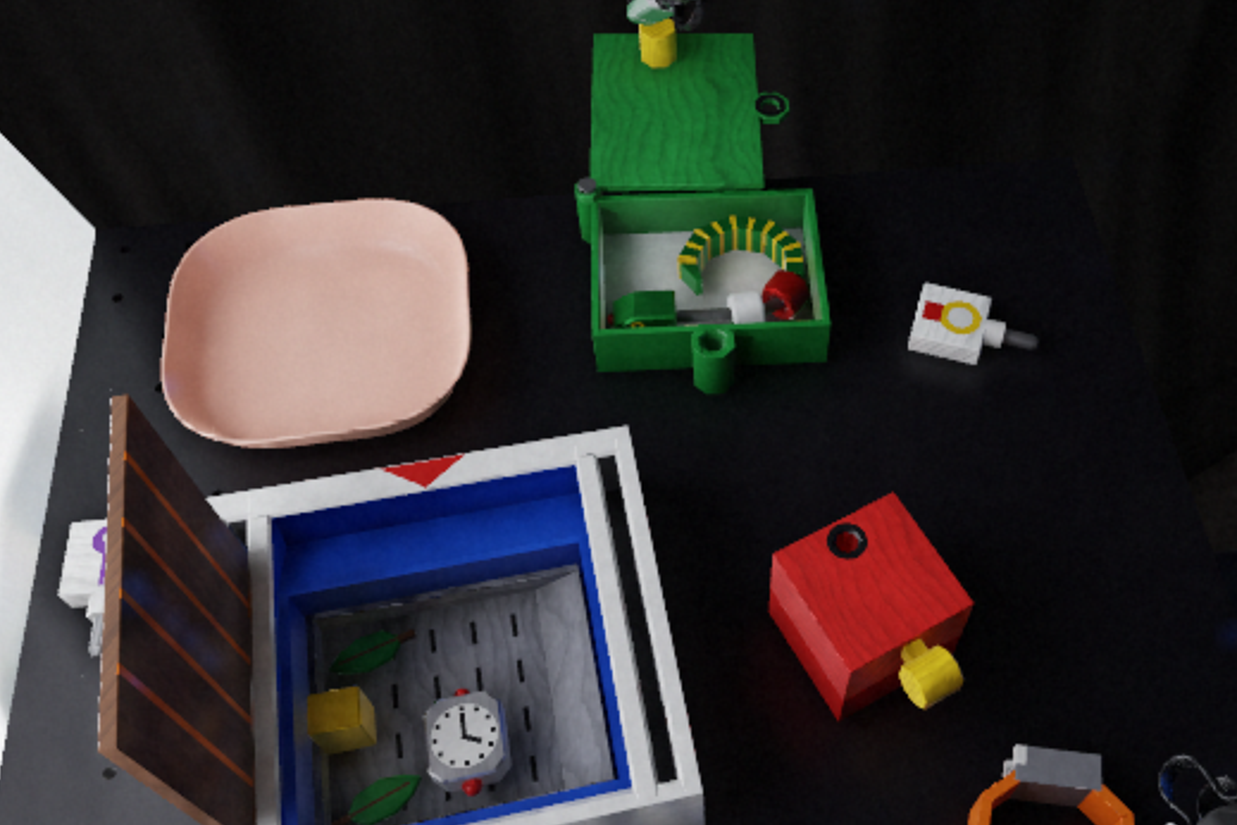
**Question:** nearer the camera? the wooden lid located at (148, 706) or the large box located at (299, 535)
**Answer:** the wooden lid

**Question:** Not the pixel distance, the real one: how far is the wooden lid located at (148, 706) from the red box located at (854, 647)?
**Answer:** 230 mm

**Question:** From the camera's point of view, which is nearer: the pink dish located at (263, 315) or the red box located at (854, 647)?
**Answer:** the red box

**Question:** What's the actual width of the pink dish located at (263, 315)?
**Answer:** 133 mm

